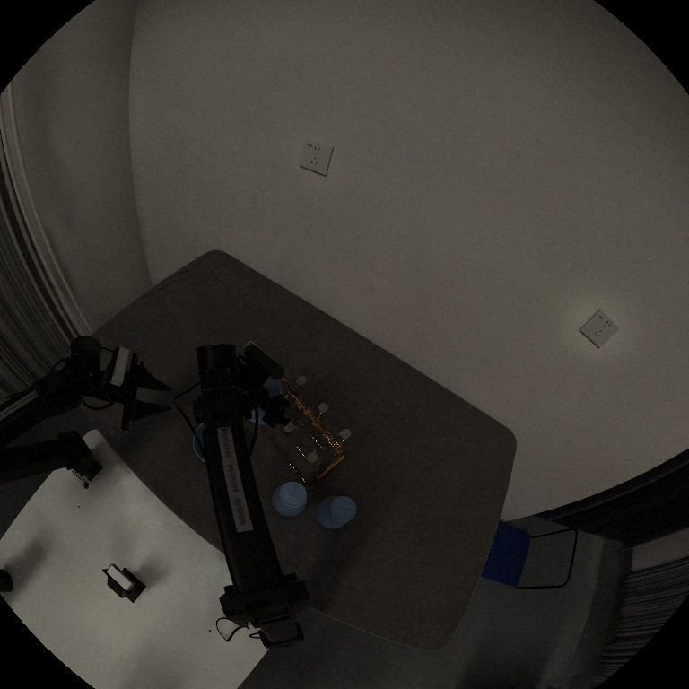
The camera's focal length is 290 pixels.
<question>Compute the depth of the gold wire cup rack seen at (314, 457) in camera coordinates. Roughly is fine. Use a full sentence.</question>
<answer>Seen from the camera, the gold wire cup rack seen at (314, 457) lies at a depth of 0.58m.</answer>
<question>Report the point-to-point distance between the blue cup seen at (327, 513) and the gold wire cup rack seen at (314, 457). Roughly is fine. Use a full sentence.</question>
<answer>The Euclidean distance from the blue cup seen at (327, 513) to the gold wire cup rack seen at (314, 457) measures 0.13m.</answer>
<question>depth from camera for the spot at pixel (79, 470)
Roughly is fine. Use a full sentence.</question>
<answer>Looking through the camera, the spot at pixel (79, 470) is about 0.42m away.</answer>
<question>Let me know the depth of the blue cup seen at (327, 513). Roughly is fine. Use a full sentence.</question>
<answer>From the look of it, the blue cup seen at (327, 513) is 0.56m from the camera.</answer>
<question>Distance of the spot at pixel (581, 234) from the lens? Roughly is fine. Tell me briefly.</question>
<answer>The spot at pixel (581, 234) sits 0.47m from the camera.</answer>
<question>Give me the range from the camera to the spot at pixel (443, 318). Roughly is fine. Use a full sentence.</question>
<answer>The range from the camera to the spot at pixel (443, 318) is 0.81m.</answer>
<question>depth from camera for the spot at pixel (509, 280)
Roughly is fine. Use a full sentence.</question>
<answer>Seen from the camera, the spot at pixel (509, 280) lies at a depth of 0.63m.</answer>
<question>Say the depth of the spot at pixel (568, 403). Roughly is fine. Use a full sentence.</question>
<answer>From where the picture was taken, the spot at pixel (568, 403) is about 0.73m away.</answer>
